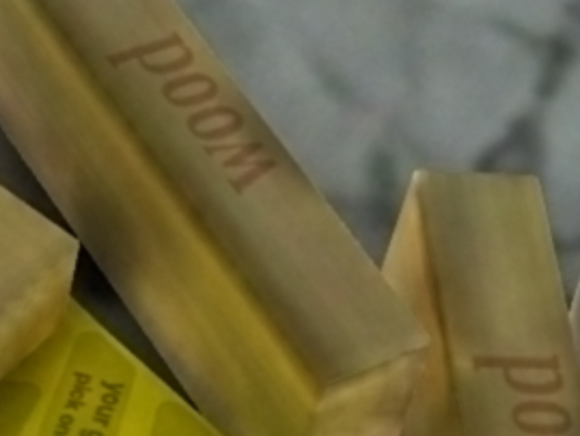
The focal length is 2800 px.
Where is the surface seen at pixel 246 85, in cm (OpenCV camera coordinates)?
(-0.5, -1.7, 35.0)

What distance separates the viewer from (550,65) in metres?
0.363

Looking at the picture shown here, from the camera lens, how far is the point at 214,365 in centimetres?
30.7

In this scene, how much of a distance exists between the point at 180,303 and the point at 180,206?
0.013 metres

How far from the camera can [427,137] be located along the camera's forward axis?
1.150 ft

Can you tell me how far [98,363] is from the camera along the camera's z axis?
1.024ft

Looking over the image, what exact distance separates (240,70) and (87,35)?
0.041 meters

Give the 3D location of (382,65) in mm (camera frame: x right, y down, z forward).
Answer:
(12, -19, 357)

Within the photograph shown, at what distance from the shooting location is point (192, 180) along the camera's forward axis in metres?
0.303

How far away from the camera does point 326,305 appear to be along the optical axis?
0.968ft

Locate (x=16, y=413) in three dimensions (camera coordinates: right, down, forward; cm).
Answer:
(-3.0, 2.1, 30.6)

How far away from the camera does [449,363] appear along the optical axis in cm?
29.4

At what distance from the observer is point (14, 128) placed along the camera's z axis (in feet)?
1.093

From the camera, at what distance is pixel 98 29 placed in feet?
1.034

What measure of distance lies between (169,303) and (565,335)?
0.148ft
